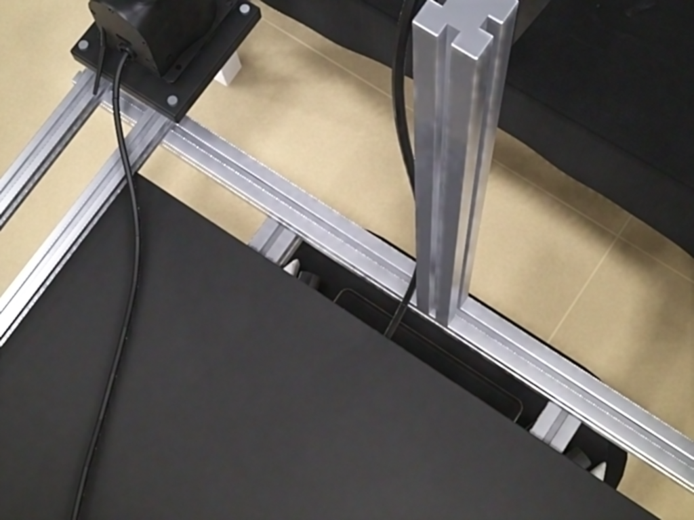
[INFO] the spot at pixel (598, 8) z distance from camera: 0.970 metres
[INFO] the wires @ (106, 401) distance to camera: 0.895 metres
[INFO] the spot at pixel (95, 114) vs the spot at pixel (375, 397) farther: The spot at pixel (95, 114)
